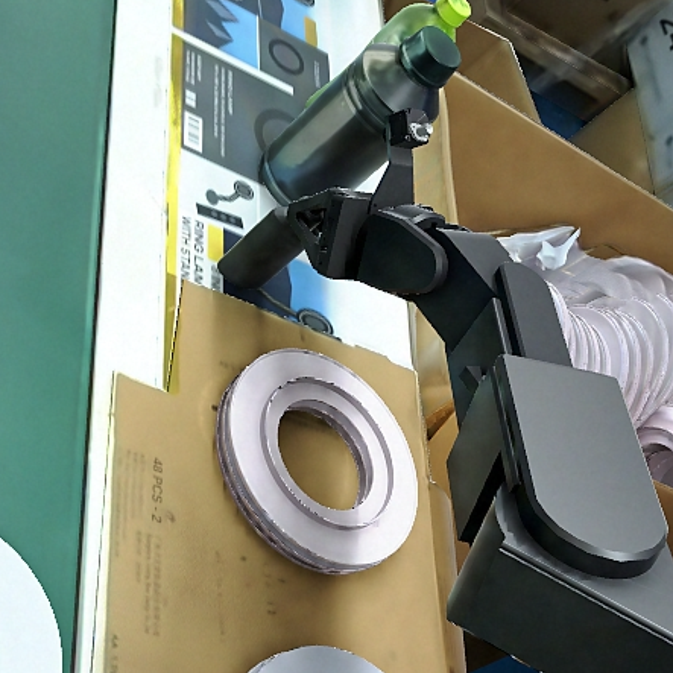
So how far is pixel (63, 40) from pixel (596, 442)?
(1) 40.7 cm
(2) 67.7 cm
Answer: 2
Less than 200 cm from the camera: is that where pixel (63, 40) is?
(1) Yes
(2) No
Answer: 1
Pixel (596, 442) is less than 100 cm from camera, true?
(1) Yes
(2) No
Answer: 1
